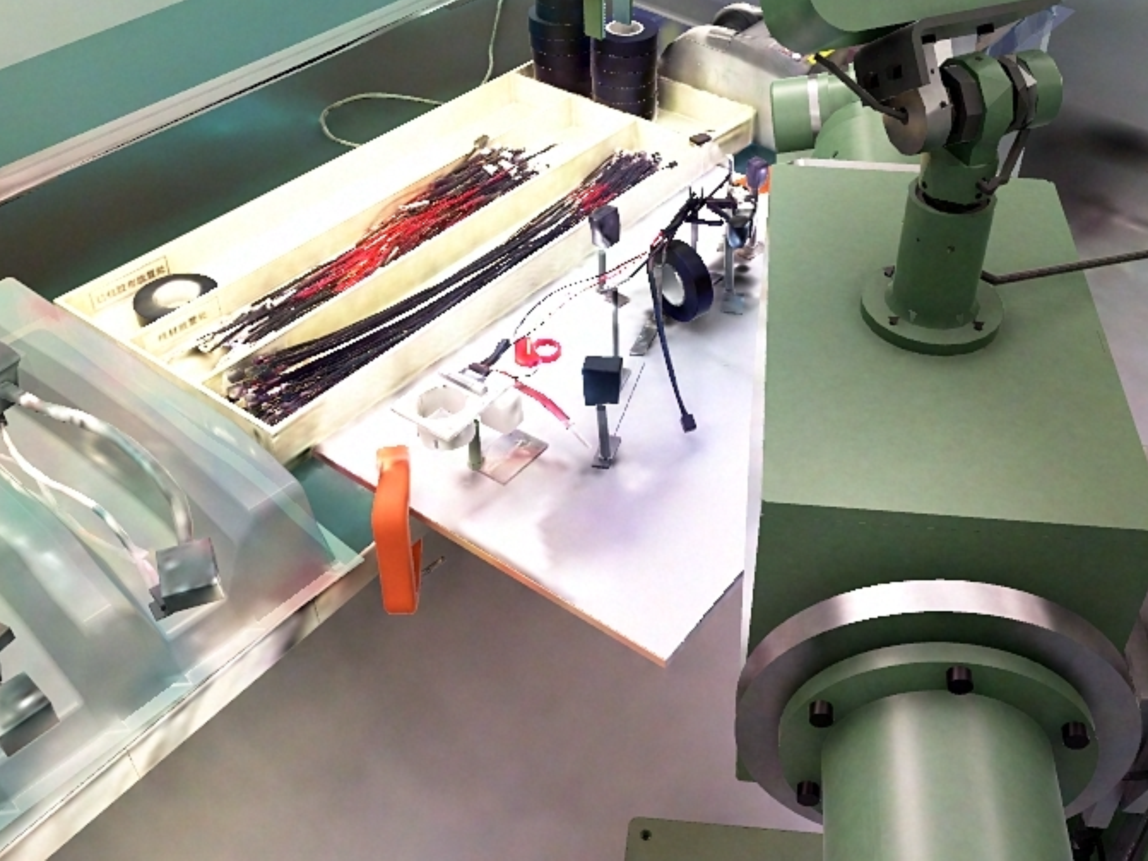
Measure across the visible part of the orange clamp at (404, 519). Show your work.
Real size: about 13.0 cm
Edges: (394, 445), (417, 602)
Apparent size = sqrt((417 - 394)^2 + (602 - 445)^2) = 159 px
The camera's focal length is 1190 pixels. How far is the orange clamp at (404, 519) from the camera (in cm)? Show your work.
Distance from the camera = focal length * real size / apparent size = 1190 * 13.0 / 159 = 97.3 cm
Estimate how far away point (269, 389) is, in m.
1.027
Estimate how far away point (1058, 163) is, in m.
3.039
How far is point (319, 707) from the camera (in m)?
1.738
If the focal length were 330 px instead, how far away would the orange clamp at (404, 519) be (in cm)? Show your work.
Distance from the camera = focal length * real size / apparent size = 330 * 13.0 / 159 = 27.0 cm
